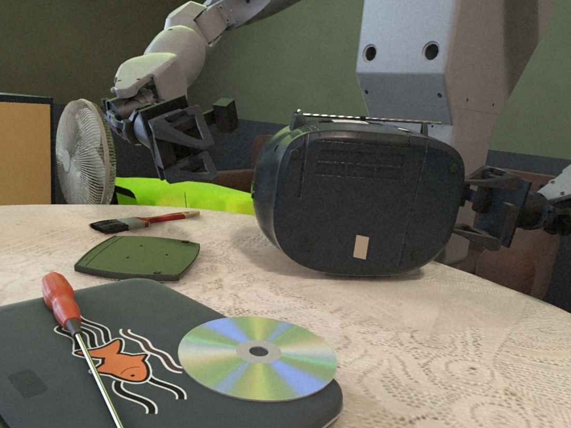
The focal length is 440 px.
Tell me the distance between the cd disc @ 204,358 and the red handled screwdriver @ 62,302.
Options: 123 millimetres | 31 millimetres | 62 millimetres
123 millimetres
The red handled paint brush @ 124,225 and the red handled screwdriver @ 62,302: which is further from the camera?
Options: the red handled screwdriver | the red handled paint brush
the red handled paint brush
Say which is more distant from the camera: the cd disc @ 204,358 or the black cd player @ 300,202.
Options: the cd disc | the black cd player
the black cd player
